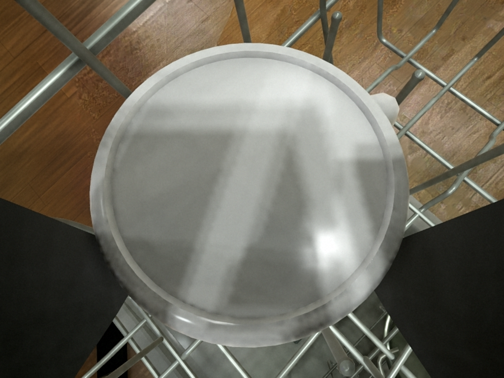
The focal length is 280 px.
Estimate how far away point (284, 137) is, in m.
0.071
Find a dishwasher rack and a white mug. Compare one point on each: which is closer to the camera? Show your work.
Dishwasher rack: at (463, 169), depth ≈ 11.5 cm
White mug: at (298, 217), depth ≈ 6.5 cm
Depths: 6.5 < 11.5
Answer: white mug
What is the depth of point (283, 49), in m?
0.078
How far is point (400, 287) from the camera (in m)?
0.069
